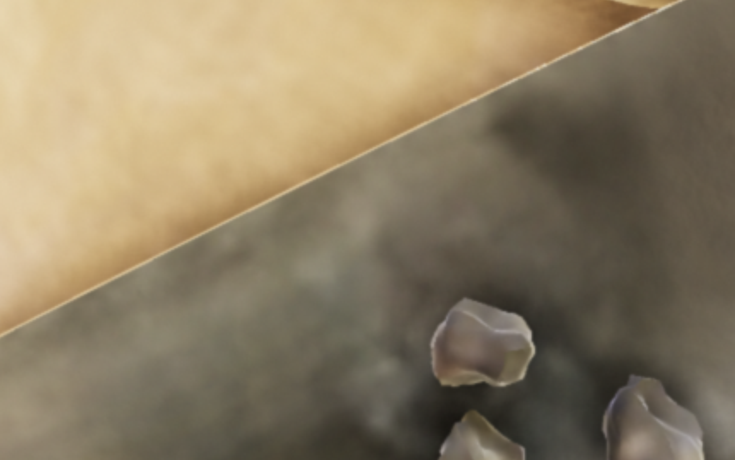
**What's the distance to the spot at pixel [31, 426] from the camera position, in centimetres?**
The depth is 16.5 cm.

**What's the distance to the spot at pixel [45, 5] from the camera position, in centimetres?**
The depth is 18.2 cm.

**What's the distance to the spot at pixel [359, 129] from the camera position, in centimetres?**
The depth is 18.5 cm.

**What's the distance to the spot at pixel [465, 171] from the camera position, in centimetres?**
The depth is 16.2 cm.

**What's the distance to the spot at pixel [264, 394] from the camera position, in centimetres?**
The depth is 16.7 cm.

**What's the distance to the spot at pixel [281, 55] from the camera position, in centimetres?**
The depth is 18.4 cm.

